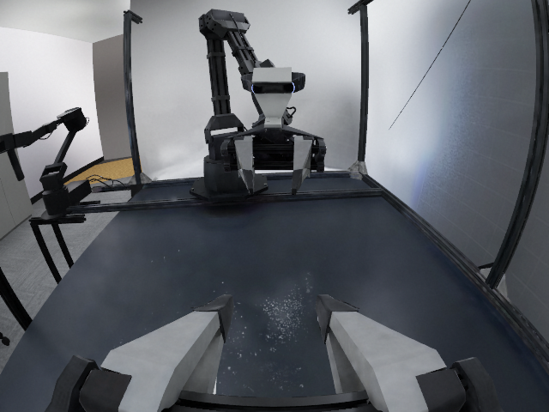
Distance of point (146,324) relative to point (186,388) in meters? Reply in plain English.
The real-world distance between point (186,388) and point (146,324) is approximately 0.266 m.
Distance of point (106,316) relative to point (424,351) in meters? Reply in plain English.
The real-world distance between point (424,351) and point (106,316) is approximately 0.394 m.
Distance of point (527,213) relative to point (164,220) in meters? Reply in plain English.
The real-world distance between point (164,220) and point (527,213) is approximately 0.709 m.
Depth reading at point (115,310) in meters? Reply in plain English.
From where the picture was taken, point (115,310) is about 0.311 m away.
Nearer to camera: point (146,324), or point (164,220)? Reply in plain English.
When point (146,324) and point (164,220) are compared by distance to the camera, the closer is point (146,324).
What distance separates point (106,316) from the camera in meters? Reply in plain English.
The range from the camera to point (106,316) is 0.297 m.
